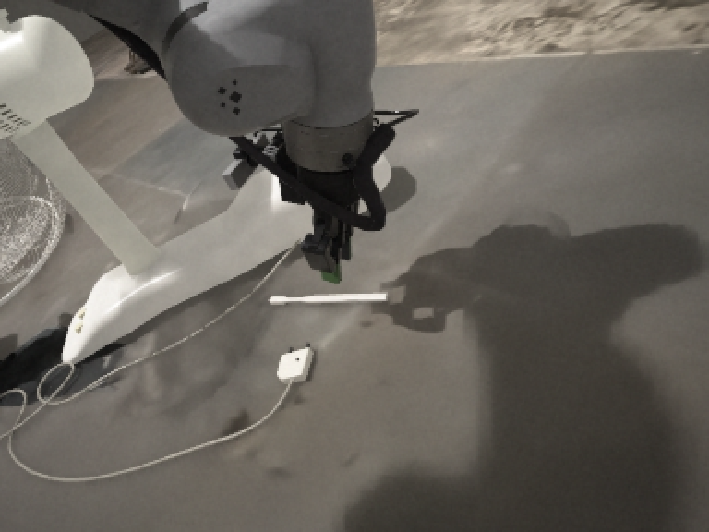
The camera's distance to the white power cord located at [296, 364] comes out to 64.1 cm.
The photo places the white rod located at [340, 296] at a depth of 71.0 cm.
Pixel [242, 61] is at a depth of 38.5 cm.
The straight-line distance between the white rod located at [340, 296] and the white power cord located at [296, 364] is 11.7 cm.
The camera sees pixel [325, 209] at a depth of 53.1 cm.
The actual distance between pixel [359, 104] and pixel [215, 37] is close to 13.6 cm.
